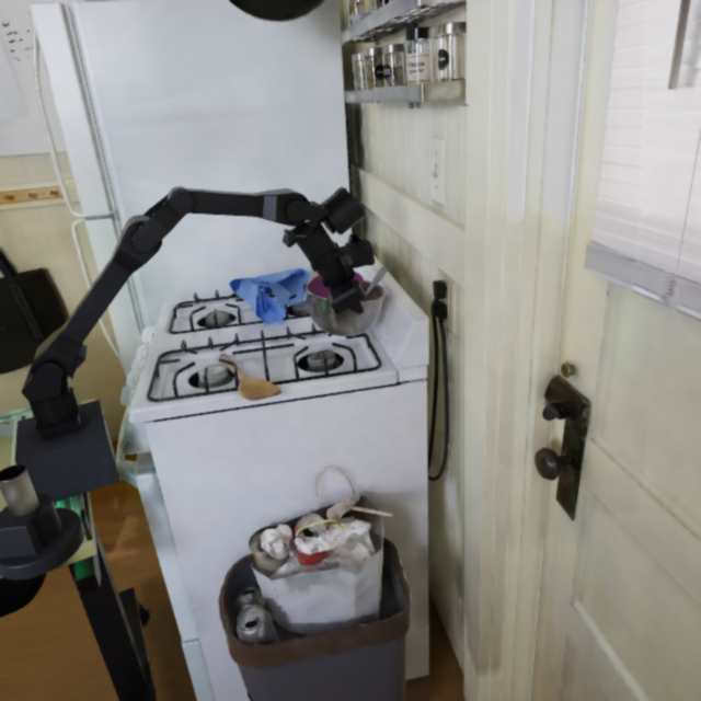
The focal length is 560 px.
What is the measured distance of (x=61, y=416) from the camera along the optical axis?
37.72 inches

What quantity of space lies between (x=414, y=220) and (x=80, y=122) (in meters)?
0.899

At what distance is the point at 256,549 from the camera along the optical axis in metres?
1.091

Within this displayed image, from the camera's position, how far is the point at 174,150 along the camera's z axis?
1.492 metres

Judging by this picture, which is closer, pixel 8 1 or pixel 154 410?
pixel 154 410

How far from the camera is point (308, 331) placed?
4.299ft

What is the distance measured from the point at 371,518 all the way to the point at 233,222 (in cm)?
91.6

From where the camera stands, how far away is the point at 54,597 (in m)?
1.837

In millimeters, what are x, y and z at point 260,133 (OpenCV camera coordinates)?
(-243, -585, 1513)

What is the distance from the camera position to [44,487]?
0.943 metres

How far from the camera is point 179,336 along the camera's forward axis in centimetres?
133.1

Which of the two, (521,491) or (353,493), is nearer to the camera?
(521,491)

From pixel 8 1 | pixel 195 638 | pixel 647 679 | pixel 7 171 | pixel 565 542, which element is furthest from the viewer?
pixel 7 171

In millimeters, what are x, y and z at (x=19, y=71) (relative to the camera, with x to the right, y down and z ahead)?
(-1183, -995, 2006)

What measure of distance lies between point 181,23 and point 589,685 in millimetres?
1697

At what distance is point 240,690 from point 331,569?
0.577 m

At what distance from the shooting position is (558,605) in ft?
3.634
